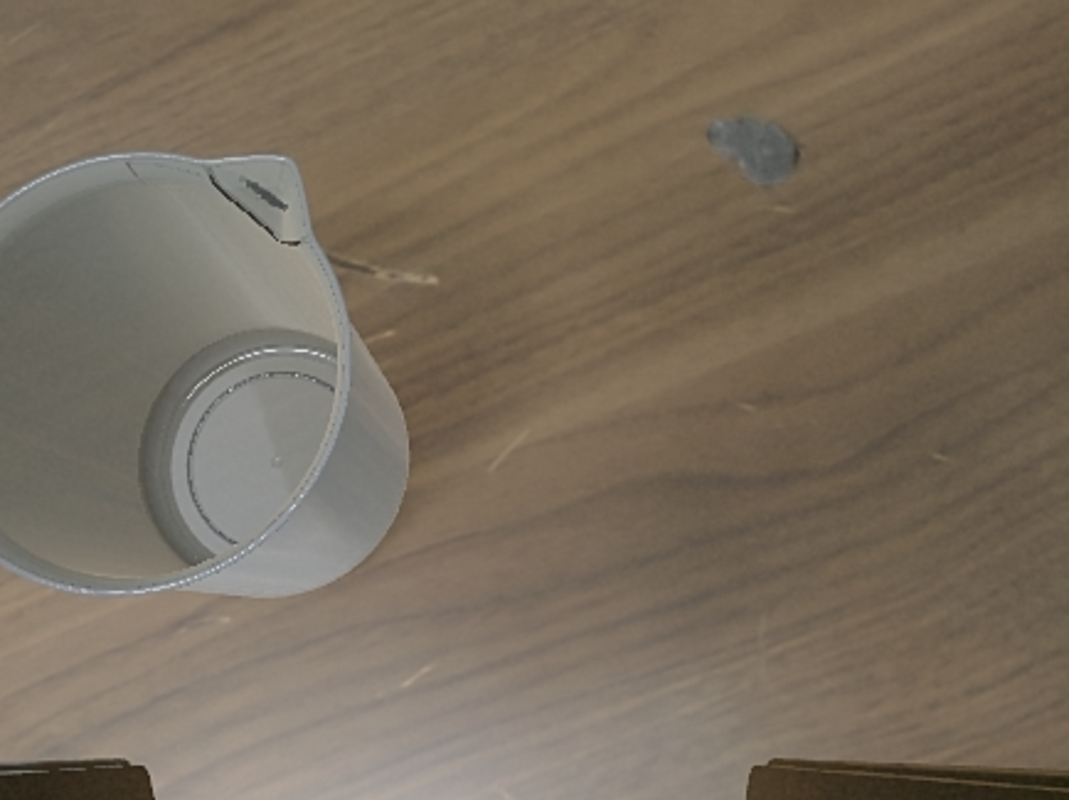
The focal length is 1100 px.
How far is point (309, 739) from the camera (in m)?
0.267
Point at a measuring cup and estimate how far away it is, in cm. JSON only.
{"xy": [200, 397], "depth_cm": 27.9}
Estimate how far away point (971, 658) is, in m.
0.258
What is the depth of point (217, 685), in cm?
27.1
